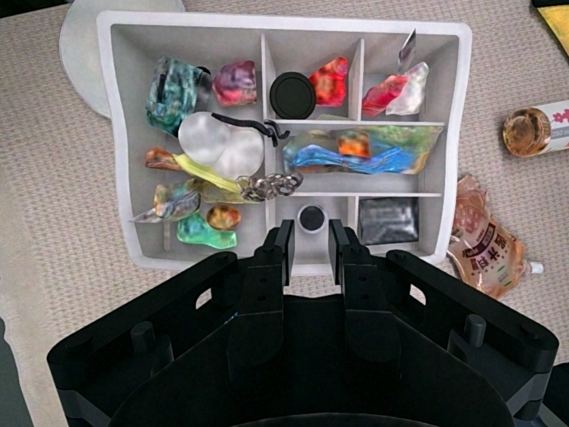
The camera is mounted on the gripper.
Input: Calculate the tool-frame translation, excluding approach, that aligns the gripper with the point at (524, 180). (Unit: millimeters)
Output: right 331 mm and down 20 mm
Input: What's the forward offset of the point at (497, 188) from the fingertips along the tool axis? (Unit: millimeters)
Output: around 235 mm
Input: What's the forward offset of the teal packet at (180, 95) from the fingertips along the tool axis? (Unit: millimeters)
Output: around 33 mm
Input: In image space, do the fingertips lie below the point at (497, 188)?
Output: yep
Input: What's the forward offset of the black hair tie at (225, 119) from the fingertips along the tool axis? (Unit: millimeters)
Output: around 11 mm
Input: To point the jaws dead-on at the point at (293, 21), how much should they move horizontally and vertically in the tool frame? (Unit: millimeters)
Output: left 9 mm and up 121 mm
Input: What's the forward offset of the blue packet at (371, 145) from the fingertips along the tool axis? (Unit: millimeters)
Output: around 35 mm
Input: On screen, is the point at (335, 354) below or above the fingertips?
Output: below
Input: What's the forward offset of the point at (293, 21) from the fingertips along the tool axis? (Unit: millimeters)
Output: around 24 mm
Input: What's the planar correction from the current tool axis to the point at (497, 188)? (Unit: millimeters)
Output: right 288 mm and down 33 mm
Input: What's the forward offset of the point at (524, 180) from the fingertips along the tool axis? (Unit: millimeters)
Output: around 239 mm
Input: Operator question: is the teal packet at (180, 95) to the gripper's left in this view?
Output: yep
